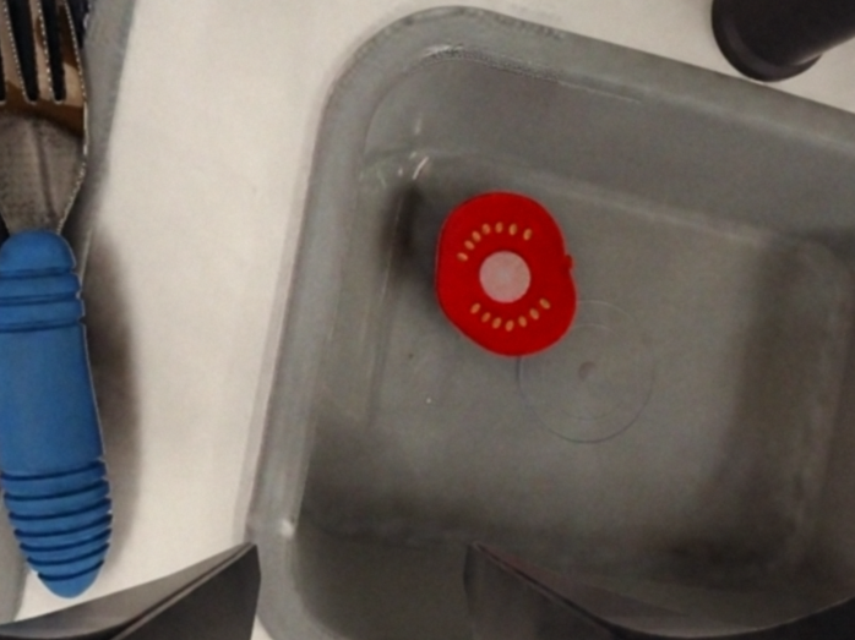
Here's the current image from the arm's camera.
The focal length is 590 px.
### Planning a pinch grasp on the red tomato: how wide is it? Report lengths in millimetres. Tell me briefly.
Best guess: 49 mm.

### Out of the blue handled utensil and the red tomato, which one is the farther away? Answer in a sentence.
That's the red tomato.

